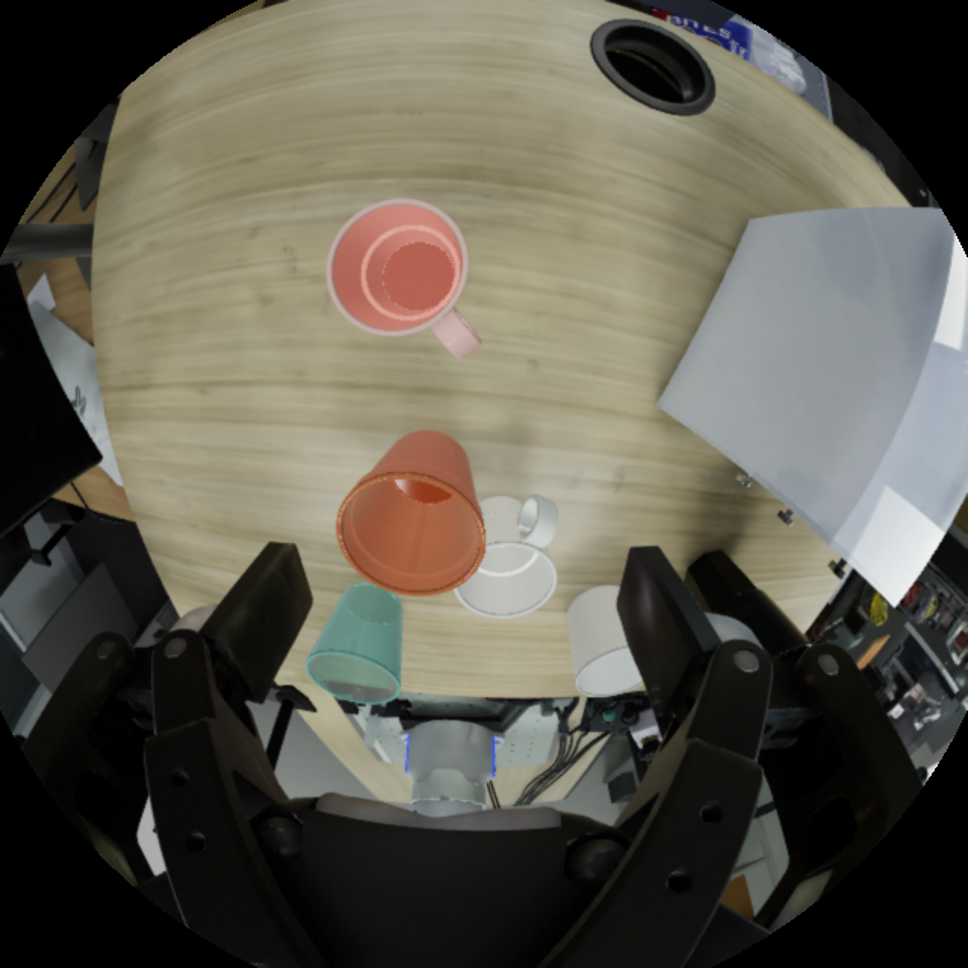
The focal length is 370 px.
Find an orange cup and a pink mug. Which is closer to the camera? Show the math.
Orange cup: at (424, 477), depth ~ 15.9 cm
Pink mug: at (410, 276), depth ~ 18.8 cm
Depths: 15.9 < 18.8
Answer: orange cup
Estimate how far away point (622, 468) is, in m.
0.252
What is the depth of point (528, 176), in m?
0.161
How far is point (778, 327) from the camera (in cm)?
13.3
